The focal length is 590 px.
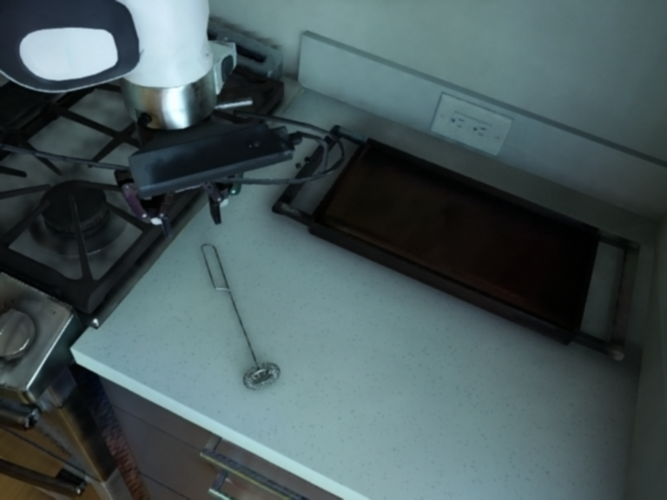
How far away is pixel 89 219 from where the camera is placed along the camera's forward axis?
82.7cm

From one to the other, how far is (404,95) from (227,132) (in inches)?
21.23

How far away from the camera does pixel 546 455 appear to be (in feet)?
2.295

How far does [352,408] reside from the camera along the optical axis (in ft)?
2.320

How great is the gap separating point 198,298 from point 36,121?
1.295ft

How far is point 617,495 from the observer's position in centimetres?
67.9

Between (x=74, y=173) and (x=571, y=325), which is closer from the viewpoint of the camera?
(x=571, y=325)

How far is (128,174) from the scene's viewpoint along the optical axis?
619 millimetres

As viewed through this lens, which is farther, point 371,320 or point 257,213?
point 257,213

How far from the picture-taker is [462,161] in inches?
39.92

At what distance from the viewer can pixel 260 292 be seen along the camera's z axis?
0.795 meters

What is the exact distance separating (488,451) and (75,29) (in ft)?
1.990

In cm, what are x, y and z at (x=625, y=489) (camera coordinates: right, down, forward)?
(34.0, 27.9, 68.5)

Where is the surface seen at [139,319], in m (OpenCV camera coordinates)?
(-0.247, 0.089, 0.748)

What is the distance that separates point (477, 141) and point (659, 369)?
0.463m

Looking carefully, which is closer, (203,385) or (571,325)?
(203,385)

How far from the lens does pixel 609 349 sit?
764 mm
